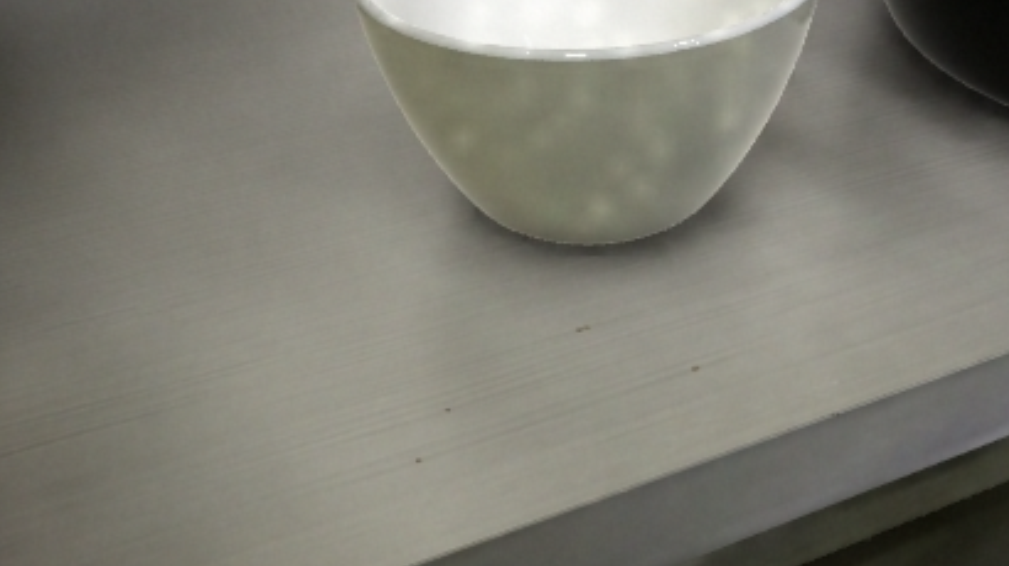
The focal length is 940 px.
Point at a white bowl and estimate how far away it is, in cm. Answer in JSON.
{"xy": [535, 77], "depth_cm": 21.6}
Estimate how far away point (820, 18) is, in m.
0.400
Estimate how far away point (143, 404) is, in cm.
23.7
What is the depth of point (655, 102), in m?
0.222
